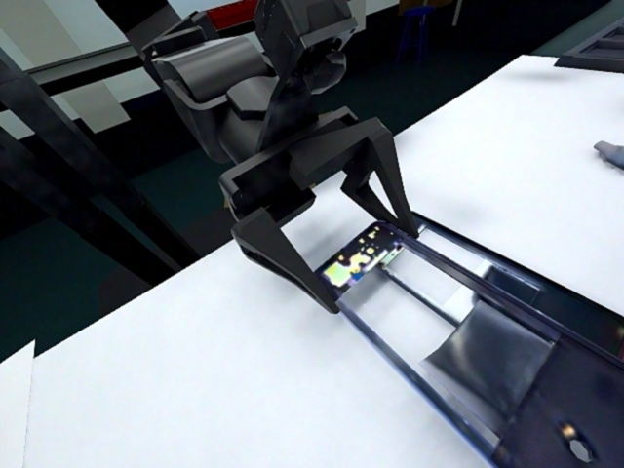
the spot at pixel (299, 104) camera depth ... 0.121 m
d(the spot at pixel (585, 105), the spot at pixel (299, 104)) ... 0.455 m
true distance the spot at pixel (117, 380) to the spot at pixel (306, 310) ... 0.157 m
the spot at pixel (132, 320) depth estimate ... 0.210 m
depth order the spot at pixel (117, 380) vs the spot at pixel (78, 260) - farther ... The spot at pixel (78, 260)
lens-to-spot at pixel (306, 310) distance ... 0.191 m
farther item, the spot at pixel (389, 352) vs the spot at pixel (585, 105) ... The spot at pixel (585, 105)
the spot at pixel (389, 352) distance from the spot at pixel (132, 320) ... 0.227 m
